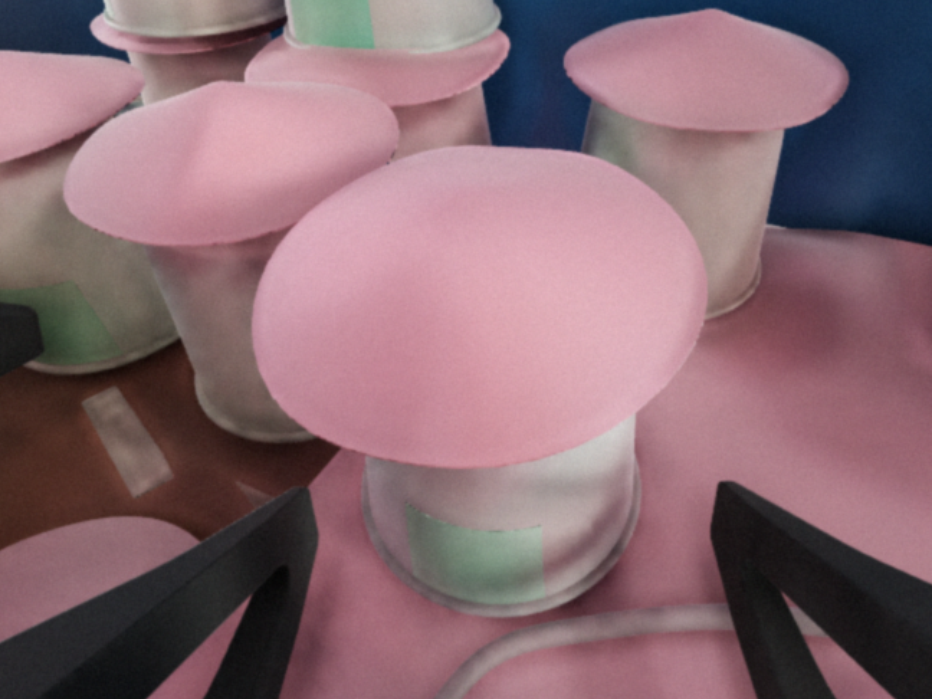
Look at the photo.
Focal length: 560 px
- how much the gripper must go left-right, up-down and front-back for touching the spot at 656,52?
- Looks like 36 mm to the right, 85 mm up and 71 mm forward.
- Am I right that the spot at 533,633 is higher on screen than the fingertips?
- No.
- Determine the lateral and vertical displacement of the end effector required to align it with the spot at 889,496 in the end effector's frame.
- Aligning the claw with the spot at 889,496 in the gripper's frame takes 93 mm to the right and 15 mm down.
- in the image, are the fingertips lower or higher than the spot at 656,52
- The fingertips are lower in the image.
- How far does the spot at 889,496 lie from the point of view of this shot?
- 139 mm, roughly.
